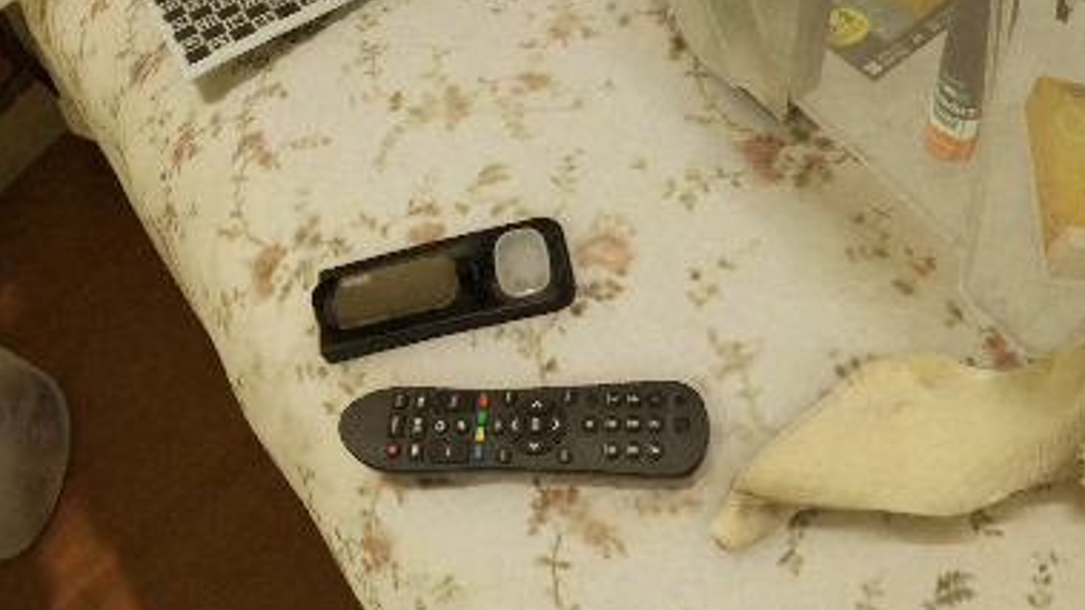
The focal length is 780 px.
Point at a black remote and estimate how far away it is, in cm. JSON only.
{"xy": [576, 433], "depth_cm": 37.1}
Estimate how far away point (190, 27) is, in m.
0.585
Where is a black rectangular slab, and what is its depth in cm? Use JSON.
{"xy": [382, 293], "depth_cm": 44.3}
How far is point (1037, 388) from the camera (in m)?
0.304
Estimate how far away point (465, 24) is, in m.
0.566
